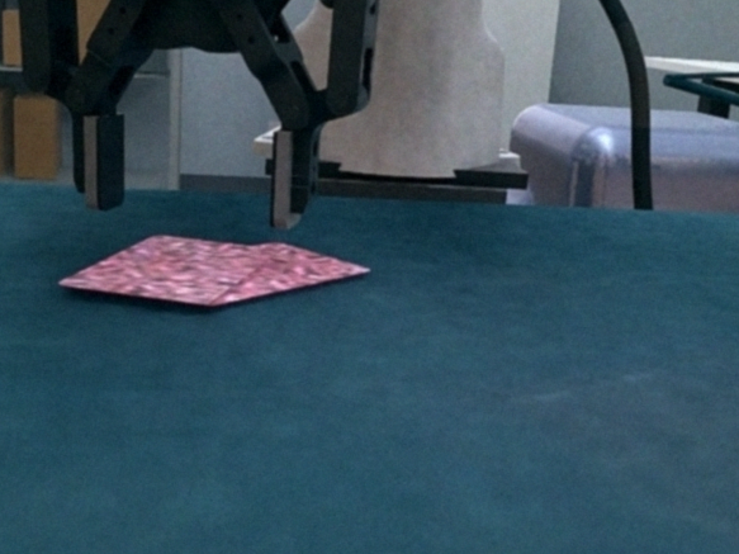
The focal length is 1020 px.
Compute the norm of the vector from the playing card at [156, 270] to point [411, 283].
101 mm or so.

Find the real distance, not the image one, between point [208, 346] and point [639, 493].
Close to 142 mm.

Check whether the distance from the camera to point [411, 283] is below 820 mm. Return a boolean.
true

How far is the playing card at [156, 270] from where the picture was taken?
385 mm or so.

